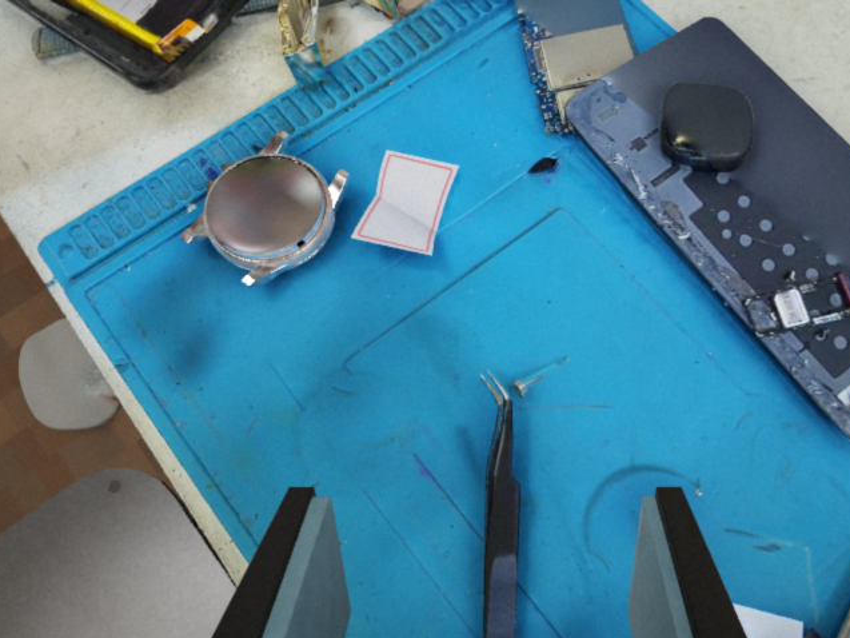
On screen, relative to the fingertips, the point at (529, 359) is higher.
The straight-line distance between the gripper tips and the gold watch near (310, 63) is 21 centimeters.
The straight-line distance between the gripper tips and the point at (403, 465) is 10 centimeters.
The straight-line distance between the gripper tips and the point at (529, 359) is 12 centimeters.
